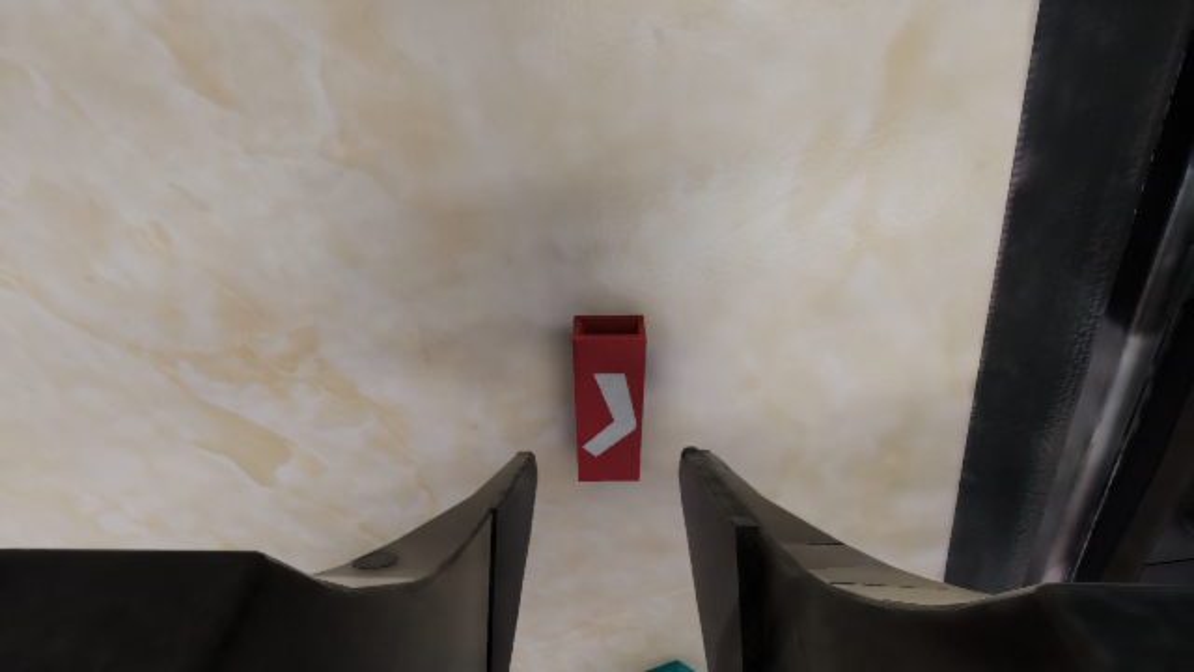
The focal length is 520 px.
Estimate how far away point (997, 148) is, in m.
0.127
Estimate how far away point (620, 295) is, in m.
0.150
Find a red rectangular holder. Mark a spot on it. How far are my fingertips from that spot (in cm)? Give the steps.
Where the fingertips would meet: pixel (613, 445), depth ≈ 14.2 cm
Red rectangular holder: pixel (605, 439), depth ≈ 16.4 cm
Ahead = object depth - fingertip depth = 16.4 - 14.2 = 2.2 cm
Right of the fingertips ≈ -0.2 cm
Down from the fingertips ≈ 0.3 cm
Total distance = √(ahead² + right² + down²) = √(2.2² + (-0.2)² + 0.3²) = 2.2 cm
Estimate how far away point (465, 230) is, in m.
0.140
